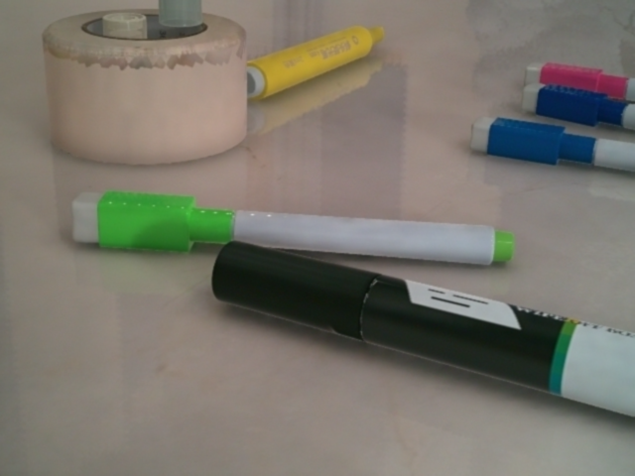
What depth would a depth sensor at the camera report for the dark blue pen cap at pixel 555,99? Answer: 37.7 cm
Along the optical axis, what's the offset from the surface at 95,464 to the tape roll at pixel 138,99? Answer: 13.5 cm
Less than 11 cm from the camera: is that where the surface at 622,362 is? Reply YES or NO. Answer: NO
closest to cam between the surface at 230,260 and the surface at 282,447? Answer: the surface at 282,447
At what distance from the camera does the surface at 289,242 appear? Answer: 25.4 cm
